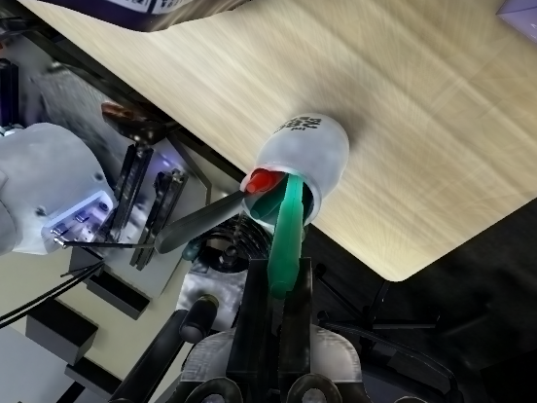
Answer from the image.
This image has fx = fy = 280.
- remaining fingertip advance to the red pen at (258, 177): 0.067m
- remaining fingertip advance to the white bottle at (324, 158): 0.098m
- remaining fingertip advance to the grey scraper: 0.055m
- lateral correction for the grey scraper: Left
- required lateral move for the red pen at (258, 177): Left
- side shift to align with the white bottle: Right: 0.020m
